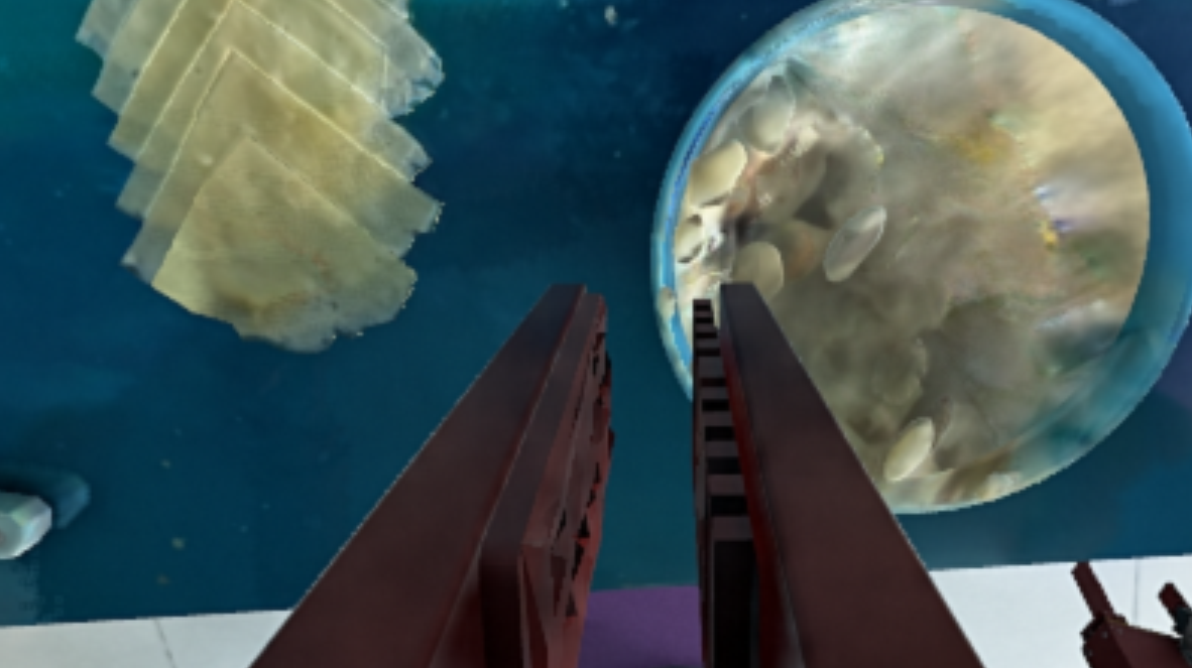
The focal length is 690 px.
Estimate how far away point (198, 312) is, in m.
0.213
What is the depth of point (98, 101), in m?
0.199
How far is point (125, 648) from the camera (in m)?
1.184
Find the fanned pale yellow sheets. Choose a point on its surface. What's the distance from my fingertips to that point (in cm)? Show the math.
Where the fingertips would meet: at (653, 379), depth ~ 7.8 cm
Fanned pale yellow sheets: at (279, 279), depth ~ 20.9 cm
Ahead = object depth - fingertip depth = 20.9 - 7.8 = 13.1 cm
Right of the fingertips ~ -11.7 cm
Down from the fingertips ~ -1.0 cm
Total distance = sqrt(ahead**2 + right**2 + down**2) = sqrt(13.1**2 + (-11.7)**2 + (-1.0)**2) = 17.6 cm
